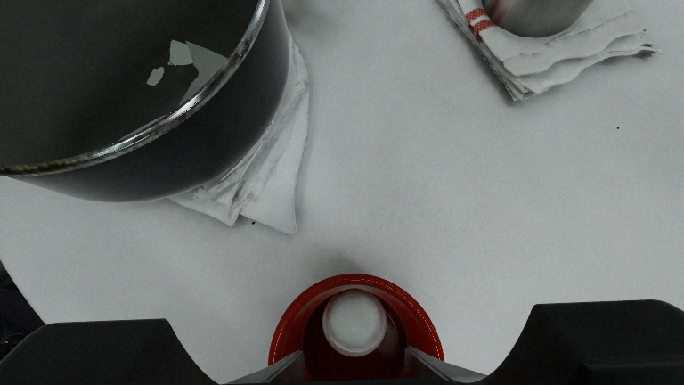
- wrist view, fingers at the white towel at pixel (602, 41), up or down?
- up
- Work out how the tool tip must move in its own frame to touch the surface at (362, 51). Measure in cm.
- right by 1.4 cm; up by 11.2 cm; forward by 24.8 cm
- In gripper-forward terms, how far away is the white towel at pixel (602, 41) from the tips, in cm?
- 21.2 cm
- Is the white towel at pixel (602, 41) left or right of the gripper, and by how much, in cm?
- right by 21.6 cm
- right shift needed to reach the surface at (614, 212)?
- yep
